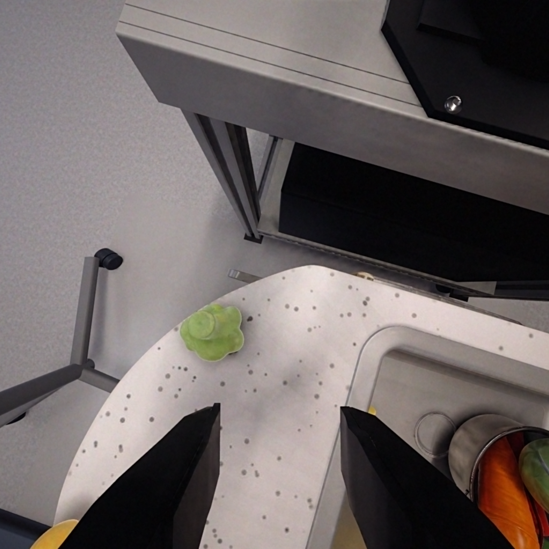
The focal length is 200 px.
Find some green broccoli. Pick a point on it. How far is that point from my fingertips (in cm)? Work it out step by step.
Where the fingertips would meet: at (280, 437), depth ≈ 7.6 cm
Green broccoli: at (207, 324), depth ≈ 9.7 cm
Ahead = object depth − fingertip depth = 9.7 − 7.6 = 2.1 cm
Right of the fingertips ≈ -3.5 cm
Down from the fingertips ≈ -3.9 cm
Straight-line distance = √(ahead² + right² + down²) = √(2.1² + (-3.5)² + (-3.9)²) = 5.6 cm
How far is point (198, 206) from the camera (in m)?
0.71
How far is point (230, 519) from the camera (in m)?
0.13
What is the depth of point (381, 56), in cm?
10.9
